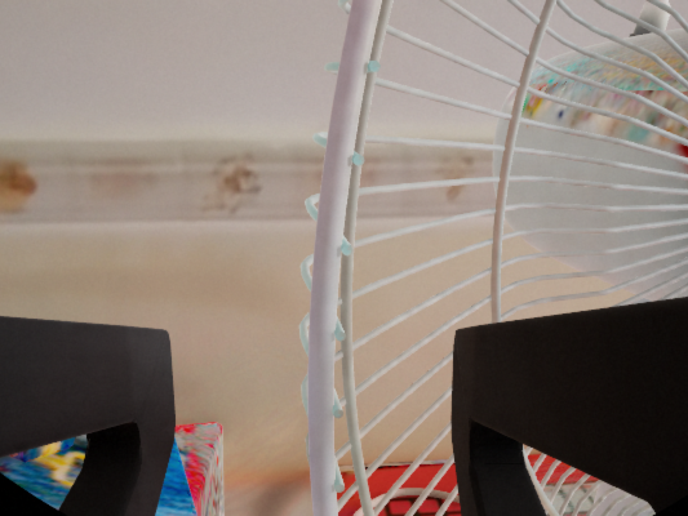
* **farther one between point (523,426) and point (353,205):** Point (353,205).
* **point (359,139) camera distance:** 13.0 cm.
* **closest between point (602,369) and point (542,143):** Point (602,369).
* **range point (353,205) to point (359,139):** 1.2 cm.
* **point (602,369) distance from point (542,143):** 26.1 cm.
